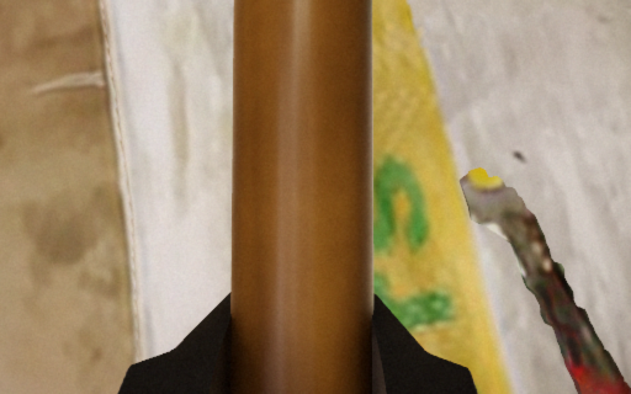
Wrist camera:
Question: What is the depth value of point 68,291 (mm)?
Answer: 198mm

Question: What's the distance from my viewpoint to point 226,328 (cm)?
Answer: 10.7cm

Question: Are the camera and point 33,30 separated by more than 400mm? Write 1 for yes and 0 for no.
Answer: 0

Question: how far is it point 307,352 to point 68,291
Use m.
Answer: 0.120m

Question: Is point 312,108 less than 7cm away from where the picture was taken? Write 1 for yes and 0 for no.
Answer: 0

